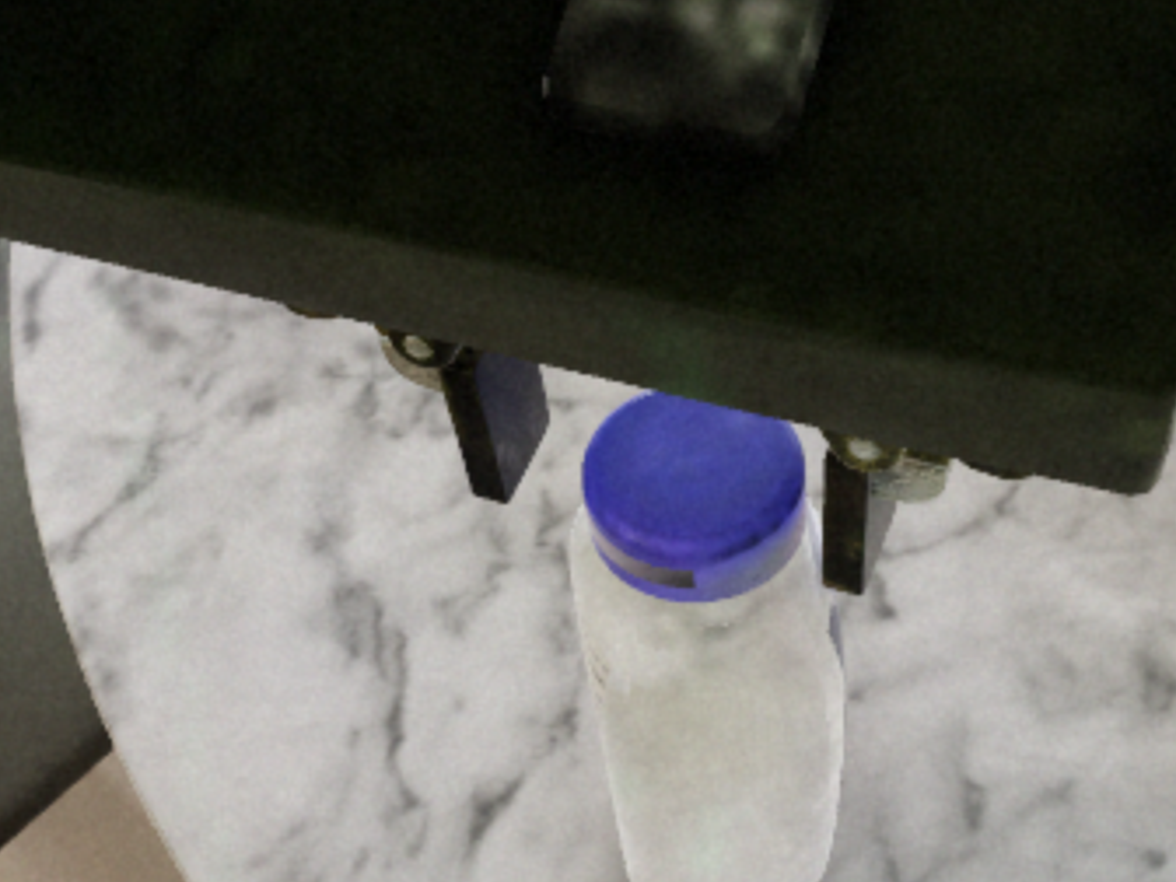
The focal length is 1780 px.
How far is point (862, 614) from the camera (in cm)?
45.2
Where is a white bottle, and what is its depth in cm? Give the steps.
Position in the image: (722, 834)
Edges: (595, 719), (846, 677)
Size in pixels = sqrt((846 - 595)^2 + (719 - 677)^2) = 254 px
Real size ≈ 4.9 cm
Depth = focal length * real size / size in pixels = 1780 * 4.9 / 254 = 34.3 cm
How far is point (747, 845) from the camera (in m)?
0.37
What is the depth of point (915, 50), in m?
0.11
